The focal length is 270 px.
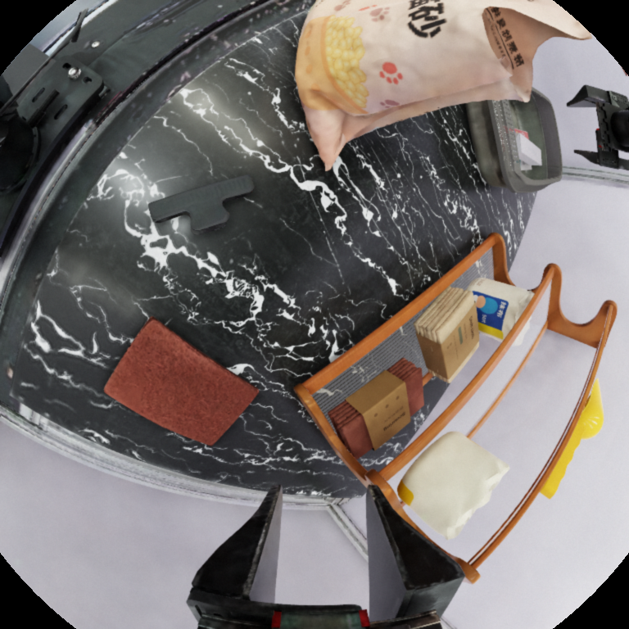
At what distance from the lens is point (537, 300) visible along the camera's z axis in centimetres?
33.4

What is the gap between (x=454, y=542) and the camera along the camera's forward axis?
0.370 metres

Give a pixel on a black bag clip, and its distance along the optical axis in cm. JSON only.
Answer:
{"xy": [206, 218], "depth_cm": 21.7}

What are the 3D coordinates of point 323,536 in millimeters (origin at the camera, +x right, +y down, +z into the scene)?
(21, 502, 471)

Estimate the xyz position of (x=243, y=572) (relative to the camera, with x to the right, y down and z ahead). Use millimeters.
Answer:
(-26, 94, 65)

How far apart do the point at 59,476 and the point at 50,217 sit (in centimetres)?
33.5

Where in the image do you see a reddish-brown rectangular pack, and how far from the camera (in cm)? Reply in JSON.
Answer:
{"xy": [388, 394], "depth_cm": 34.9}

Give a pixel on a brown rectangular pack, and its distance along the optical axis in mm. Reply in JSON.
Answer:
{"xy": [450, 350], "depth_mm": 382}

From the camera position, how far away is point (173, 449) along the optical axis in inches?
11.12

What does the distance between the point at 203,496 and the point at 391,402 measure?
0.349 m

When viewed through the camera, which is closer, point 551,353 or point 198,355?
point 198,355

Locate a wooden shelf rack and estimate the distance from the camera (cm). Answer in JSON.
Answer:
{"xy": [379, 346], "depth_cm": 37.4}

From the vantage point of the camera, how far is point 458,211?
1.339 ft

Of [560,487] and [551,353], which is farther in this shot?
[551,353]

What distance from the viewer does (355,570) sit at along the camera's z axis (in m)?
0.392

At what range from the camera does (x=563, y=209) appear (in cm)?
52.2

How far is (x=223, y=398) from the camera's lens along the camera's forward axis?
0.286 m

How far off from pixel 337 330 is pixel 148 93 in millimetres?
354

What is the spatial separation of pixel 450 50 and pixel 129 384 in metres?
0.379

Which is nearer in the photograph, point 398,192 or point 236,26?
point 236,26

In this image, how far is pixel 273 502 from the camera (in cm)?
11.3
